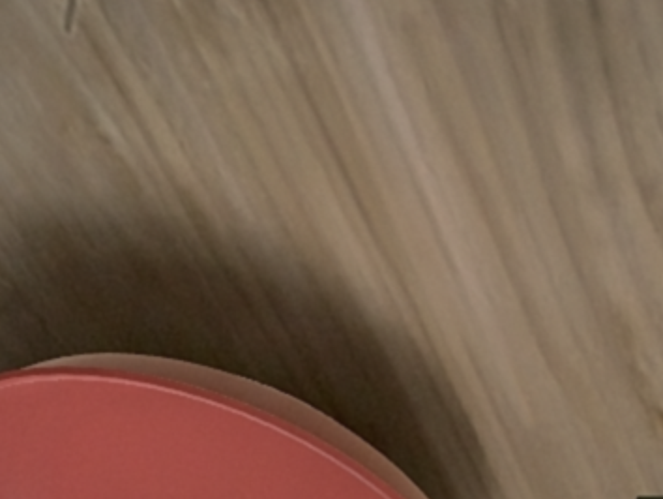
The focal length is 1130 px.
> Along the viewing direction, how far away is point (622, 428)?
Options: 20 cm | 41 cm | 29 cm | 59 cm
29 cm
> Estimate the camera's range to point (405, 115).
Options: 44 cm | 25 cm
25 cm
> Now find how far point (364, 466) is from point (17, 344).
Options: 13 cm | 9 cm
13 cm
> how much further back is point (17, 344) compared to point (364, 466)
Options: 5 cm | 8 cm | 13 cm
8 cm
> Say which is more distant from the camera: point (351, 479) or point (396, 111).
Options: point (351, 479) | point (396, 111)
point (351, 479)
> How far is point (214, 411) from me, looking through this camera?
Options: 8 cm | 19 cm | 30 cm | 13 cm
30 cm
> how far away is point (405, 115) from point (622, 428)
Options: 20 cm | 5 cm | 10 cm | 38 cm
10 cm
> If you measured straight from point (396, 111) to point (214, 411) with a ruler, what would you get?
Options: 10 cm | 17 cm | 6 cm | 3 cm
10 cm
